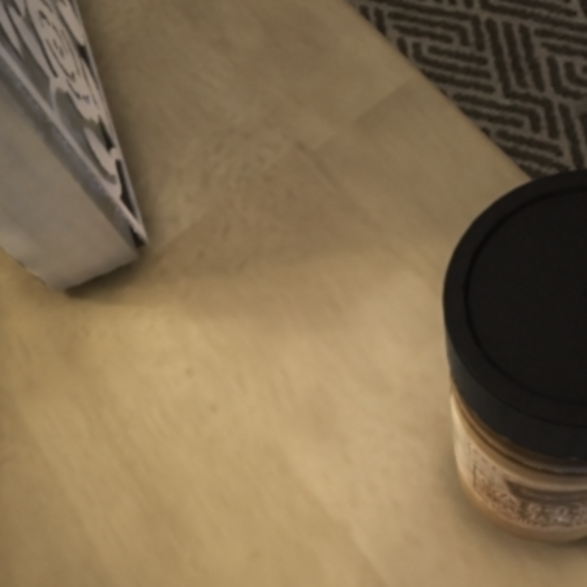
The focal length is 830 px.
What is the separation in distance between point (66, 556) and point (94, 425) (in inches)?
1.64

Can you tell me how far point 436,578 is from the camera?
0.222 metres

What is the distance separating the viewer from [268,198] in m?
0.279

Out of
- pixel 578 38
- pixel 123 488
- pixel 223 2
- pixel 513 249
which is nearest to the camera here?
pixel 513 249

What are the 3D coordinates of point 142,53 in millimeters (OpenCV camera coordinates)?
(-56, -89, 314)

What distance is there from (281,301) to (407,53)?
1179 mm

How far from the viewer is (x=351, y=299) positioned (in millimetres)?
259

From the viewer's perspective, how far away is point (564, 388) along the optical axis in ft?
0.445

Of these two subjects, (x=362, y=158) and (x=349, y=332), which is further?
(x=362, y=158)

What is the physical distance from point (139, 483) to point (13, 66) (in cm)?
12.5

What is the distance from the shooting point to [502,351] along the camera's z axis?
0.140 meters

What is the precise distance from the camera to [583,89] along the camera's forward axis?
4.187ft

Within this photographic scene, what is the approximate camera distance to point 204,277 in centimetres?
27.2

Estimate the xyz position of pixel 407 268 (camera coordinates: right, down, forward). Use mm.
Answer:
(35, -7, 259)

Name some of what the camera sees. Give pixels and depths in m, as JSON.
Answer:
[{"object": "napkin holder", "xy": [81, 86], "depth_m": 0.270}]

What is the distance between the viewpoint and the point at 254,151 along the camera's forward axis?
0.287 m

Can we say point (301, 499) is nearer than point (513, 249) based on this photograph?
No

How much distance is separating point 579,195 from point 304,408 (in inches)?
4.74
